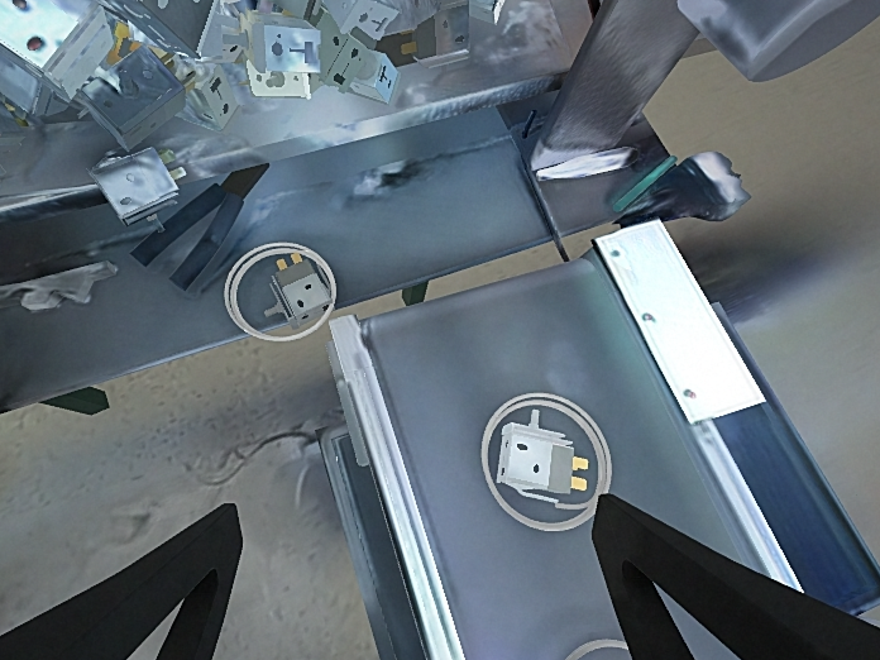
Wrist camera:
If the end effector wanted to touch pixel <449, 23>, how should it shift along each of its own axes? Answer: right by 1.2 in / up by 7.1 in / forward by 11.6 in
fingertips to the boxy electrical component at <532, 458> under 10 in? Answer: yes
Tell me which way, left or right, the TCP should go for pixel <554, 182>. Answer: right
From fingertips to pixel <459, 654>, what's the distance? Answer: about 8.1 in
Is pixel <554, 182> beyond where the jaws end up after a 6 in advance along their pointing direction? Answer: yes
